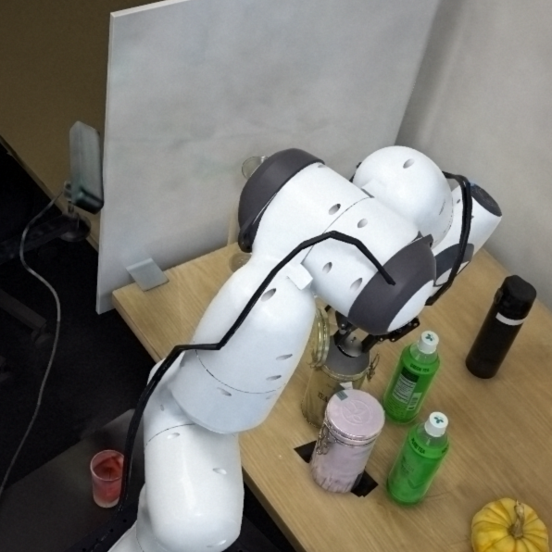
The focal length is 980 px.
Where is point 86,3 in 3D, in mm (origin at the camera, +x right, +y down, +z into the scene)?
(-474, -682, 2450)

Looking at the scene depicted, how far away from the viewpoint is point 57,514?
149.4 cm

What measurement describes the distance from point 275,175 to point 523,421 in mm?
995

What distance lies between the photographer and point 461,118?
210.5 centimetres

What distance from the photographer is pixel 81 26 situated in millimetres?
2379

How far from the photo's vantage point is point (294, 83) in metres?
1.78

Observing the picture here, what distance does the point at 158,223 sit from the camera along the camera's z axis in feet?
6.00

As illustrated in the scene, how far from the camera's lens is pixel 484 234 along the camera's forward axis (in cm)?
136.9

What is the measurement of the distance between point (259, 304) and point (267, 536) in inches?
61.71

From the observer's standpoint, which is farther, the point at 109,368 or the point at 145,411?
the point at 109,368

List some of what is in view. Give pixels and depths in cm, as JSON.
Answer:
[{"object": "pale pink canister", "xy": [344, 415], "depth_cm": 150.4}, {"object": "yellow pumpkin", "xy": [514, 551], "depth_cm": 151.0}, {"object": "black tumbler", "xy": [482, 350], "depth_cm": 177.4}, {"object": "green bottle", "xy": [420, 463], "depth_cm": 151.2}]

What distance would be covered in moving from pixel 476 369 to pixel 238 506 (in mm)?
847

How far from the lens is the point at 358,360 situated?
1.66 meters

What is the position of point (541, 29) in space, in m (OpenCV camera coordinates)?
(0.503, -0.468, 1.851)

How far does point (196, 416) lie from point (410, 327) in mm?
613

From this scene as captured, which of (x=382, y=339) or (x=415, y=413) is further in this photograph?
(x=415, y=413)

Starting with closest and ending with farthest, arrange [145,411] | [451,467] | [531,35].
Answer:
[145,411] → [451,467] → [531,35]

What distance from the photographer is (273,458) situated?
5.346 ft
